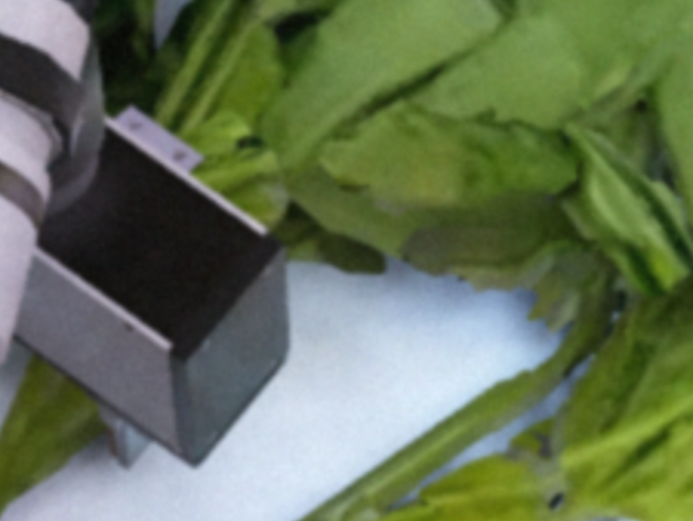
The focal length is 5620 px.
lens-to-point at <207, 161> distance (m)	1.6
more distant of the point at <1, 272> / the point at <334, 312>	point at <334, 312>
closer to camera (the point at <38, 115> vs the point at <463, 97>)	point at <38, 115>
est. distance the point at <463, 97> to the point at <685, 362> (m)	0.1
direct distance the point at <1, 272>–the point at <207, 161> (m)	0.3
